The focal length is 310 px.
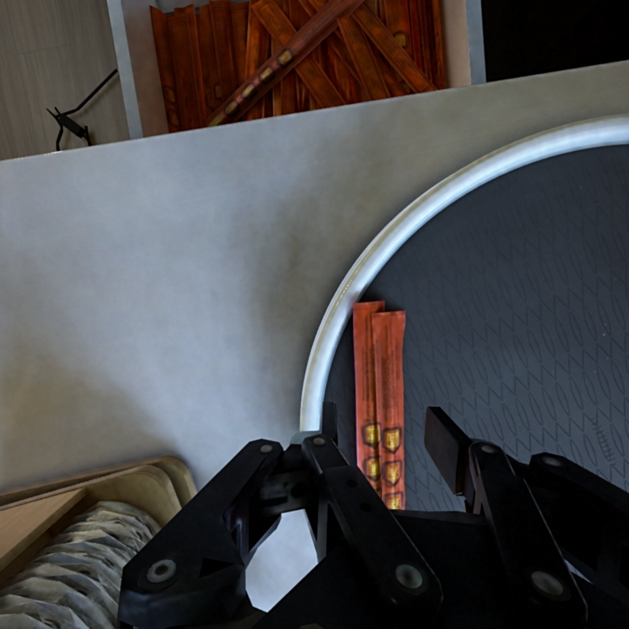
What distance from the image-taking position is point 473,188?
0.22m

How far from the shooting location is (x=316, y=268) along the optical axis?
252 mm

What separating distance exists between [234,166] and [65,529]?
30.8 cm

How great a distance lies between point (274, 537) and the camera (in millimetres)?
282

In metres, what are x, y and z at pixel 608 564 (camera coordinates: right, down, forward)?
(0.081, 0.069, 0.086)

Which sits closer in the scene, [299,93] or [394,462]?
[394,462]

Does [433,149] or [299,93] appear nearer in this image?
[433,149]

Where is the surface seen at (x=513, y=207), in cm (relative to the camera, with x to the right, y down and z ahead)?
(13.9, -7.5, 21.8)

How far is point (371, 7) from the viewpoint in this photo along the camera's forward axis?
1.161 ft

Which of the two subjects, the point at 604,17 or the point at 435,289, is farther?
the point at 604,17

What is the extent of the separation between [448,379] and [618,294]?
0.431 feet

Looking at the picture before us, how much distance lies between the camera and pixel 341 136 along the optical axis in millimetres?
240

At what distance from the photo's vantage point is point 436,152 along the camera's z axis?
23.8 cm

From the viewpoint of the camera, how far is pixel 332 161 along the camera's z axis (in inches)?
9.54

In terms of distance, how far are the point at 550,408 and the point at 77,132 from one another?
57.43 inches

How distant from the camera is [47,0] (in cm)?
104.9

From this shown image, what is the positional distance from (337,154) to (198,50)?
0.27m
